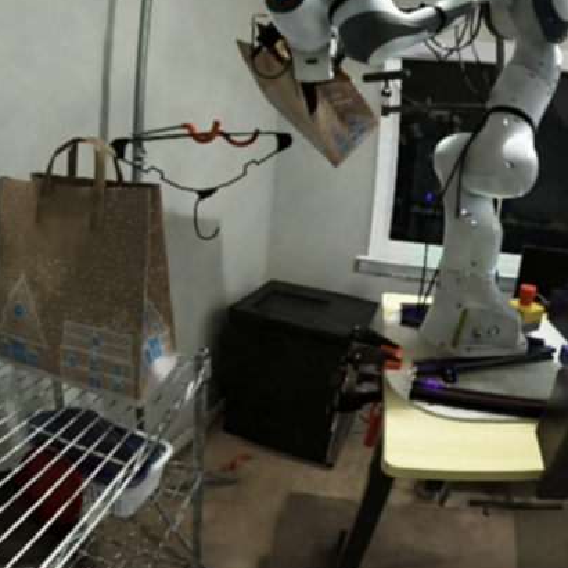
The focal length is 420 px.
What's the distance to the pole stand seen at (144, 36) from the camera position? Approximately 909mm.
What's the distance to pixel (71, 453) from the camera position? Approximately 710mm.
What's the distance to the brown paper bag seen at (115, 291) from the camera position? Approximately 610mm.
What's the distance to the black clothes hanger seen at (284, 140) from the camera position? Approximately 898mm.
